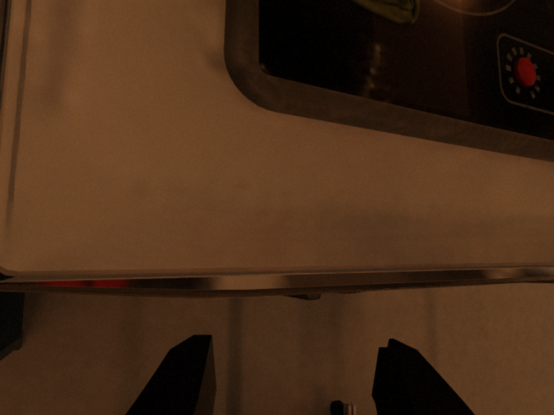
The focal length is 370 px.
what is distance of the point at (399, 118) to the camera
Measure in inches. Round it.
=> 5
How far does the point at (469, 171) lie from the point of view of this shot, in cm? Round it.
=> 14
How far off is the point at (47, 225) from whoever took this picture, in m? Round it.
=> 0.08
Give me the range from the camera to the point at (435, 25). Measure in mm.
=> 132
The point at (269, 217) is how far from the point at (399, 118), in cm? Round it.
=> 6
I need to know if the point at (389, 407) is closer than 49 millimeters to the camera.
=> No
